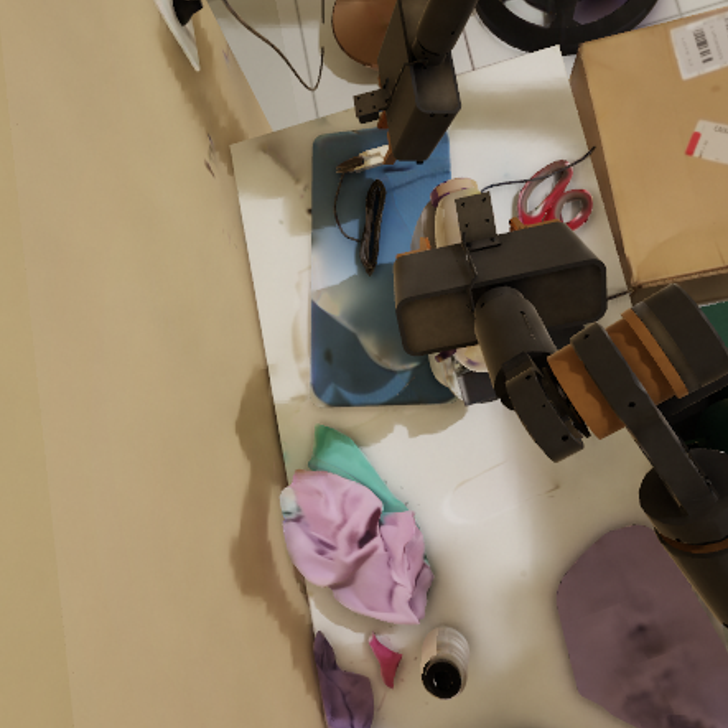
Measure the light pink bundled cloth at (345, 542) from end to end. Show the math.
Actual size: about 19.4 cm
Endpoints: (281, 510), (431, 585)
Size in the image = sqrt((431 - 281)^2 + (585 - 510)^2) = 168 px
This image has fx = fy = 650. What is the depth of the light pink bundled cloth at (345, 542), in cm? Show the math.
Depth = focal length * actual size / size in the image = 650 * 19.4 / 168 = 75.1 cm
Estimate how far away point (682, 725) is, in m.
0.689
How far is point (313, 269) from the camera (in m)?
0.855
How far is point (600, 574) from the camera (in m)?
0.716
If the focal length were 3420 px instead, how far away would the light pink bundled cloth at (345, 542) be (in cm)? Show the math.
Depth = focal length * actual size / size in the image = 3420 * 19.4 / 168 = 394.9 cm
